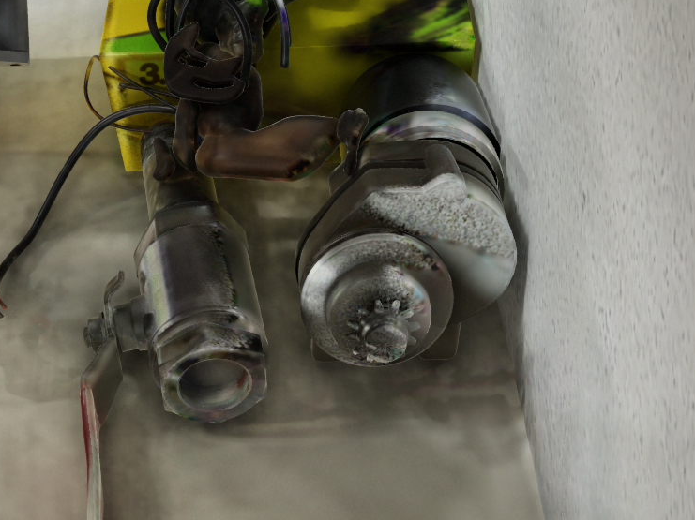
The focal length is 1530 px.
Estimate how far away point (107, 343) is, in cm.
56.5
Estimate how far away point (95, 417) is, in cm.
55.5
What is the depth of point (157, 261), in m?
0.582
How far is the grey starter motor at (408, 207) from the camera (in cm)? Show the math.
Actual size ≈ 7.1 cm
Opposite edges: (312, 218), (503, 198)
Apparent size = √((503 − 312)² + (218 − 198)²) = 192 px
Depth = focal length × actual size / apparent size = 1530 × 7.1 / 192 = 56.6 cm
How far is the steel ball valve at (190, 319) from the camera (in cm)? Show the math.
Actual size ≈ 6.7 cm
Opposite edges: (89, 319), (262, 319)
Apparent size = 262 − 89 = 173 px
Depth = focal length × actual size / apparent size = 1530 × 6.7 / 173 = 59.3 cm
